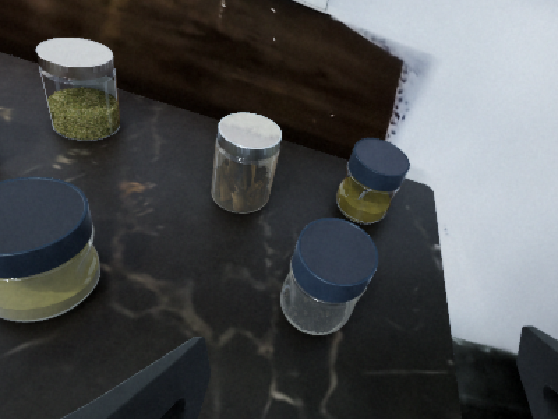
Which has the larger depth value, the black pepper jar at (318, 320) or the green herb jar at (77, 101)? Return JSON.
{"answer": "green herb jar"}
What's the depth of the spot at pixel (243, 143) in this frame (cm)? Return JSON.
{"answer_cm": 46.0}
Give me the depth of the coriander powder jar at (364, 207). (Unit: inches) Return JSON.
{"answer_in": 20.6}
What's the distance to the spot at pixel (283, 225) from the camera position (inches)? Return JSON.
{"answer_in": 21.0}
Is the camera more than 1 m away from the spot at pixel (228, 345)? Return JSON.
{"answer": false}
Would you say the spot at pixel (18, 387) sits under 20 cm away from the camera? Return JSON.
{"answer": false}
